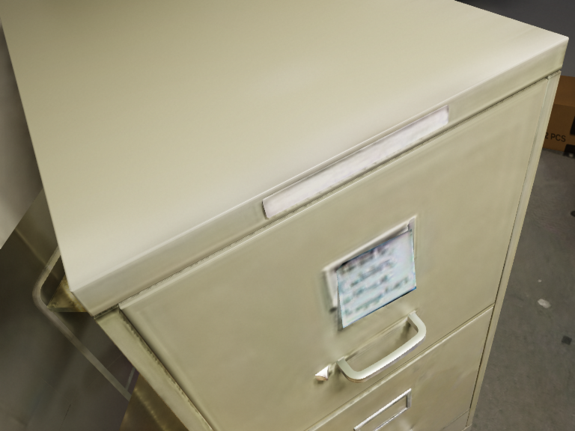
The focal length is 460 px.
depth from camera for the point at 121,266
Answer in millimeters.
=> It's 258 millimetres away.
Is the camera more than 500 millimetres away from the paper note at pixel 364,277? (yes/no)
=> no
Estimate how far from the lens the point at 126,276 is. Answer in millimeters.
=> The camera is 263 millimetres from the point at 126,276.
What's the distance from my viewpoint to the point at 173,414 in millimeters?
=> That's 1004 millimetres.
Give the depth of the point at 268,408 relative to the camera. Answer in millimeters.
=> I'd estimate 429 millimetres.
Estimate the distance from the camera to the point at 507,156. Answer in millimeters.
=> Looks like 390 millimetres.
